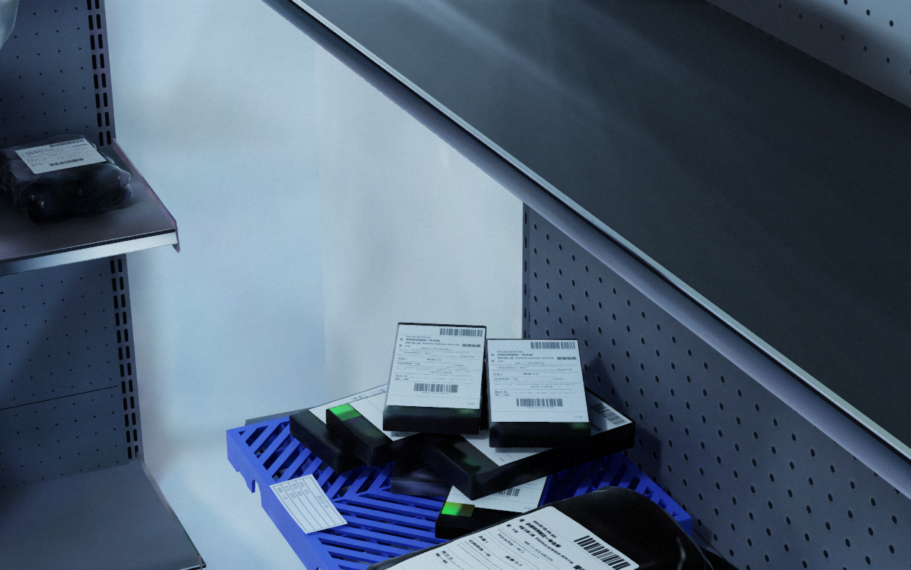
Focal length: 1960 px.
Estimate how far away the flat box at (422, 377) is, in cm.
166.8
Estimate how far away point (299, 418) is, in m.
1.688
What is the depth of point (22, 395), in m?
2.496
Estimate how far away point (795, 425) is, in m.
1.476
